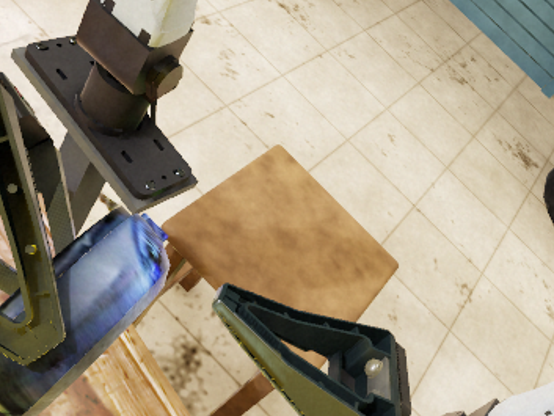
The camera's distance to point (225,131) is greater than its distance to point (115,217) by 1.60 metres.
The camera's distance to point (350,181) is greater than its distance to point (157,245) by 1.73 metres.
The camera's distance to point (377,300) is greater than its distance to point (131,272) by 1.53 metres.
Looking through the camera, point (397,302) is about 1.79 metres away.
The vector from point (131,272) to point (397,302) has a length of 1.62 metres.
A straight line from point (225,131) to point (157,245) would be 1.61 metres long.
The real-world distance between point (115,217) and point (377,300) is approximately 1.57 metres.
